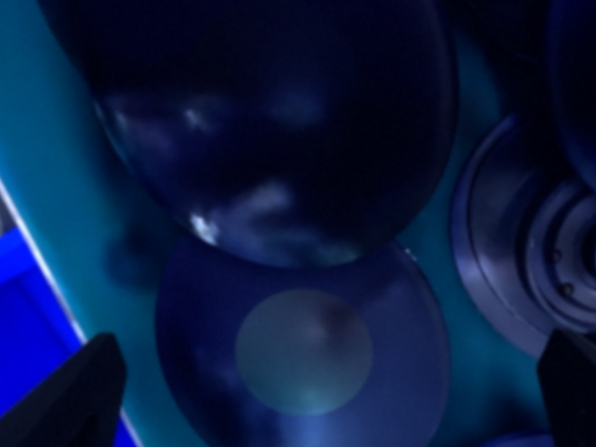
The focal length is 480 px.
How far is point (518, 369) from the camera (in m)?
0.132
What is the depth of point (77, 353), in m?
0.090
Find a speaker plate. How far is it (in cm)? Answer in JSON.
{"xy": [259, 379], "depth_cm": 11.8}
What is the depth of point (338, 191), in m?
0.101
